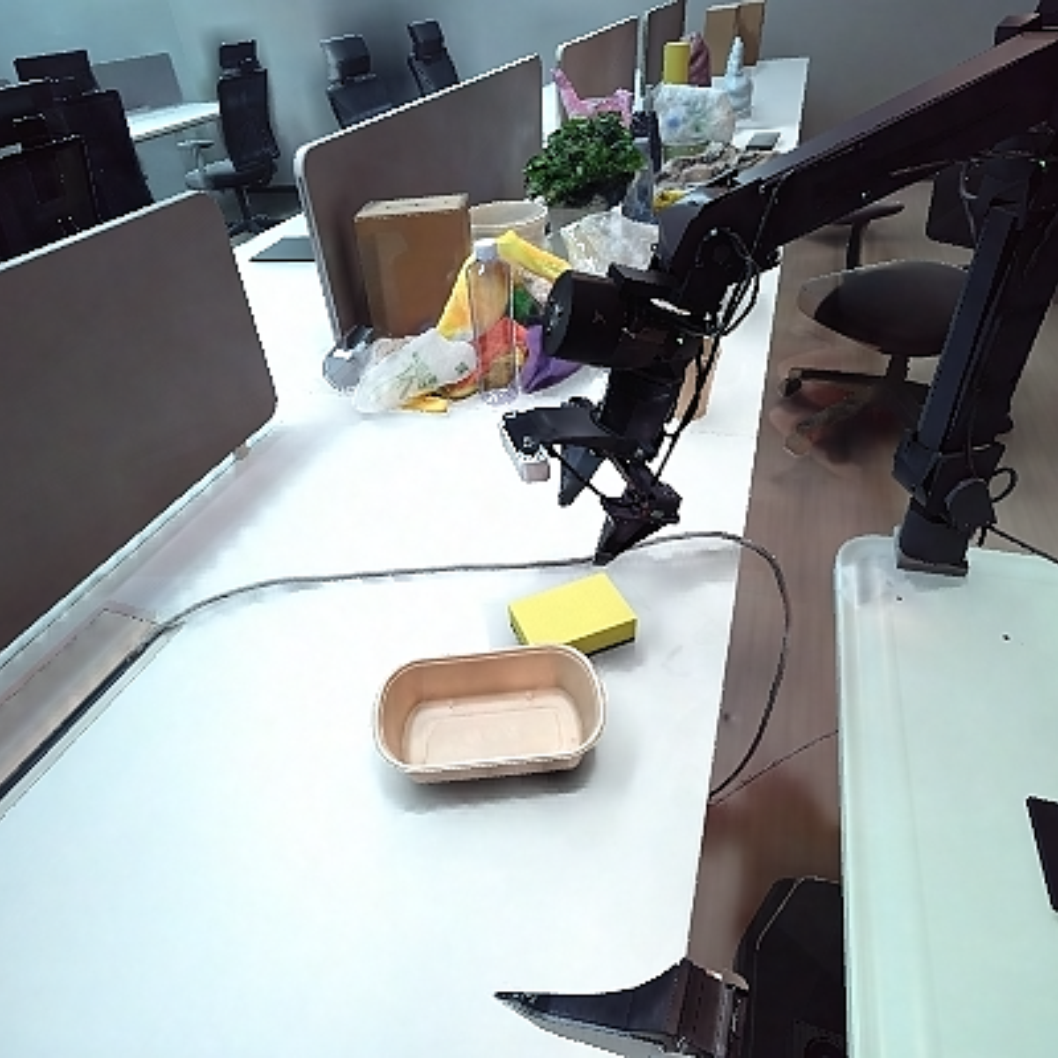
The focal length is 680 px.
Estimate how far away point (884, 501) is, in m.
1.92
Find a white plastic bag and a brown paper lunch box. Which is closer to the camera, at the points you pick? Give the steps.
White plastic bag: at (440, 366), depth ~ 102.7 cm
Brown paper lunch box: at (554, 699), depth ~ 60.6 cm
Comparison: 60.6 < 102.7
Answer: brown paper lunch box
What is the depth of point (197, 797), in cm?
56.8
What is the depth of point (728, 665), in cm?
153.0
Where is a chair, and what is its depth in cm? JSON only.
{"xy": [887, 302], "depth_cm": 186.3}
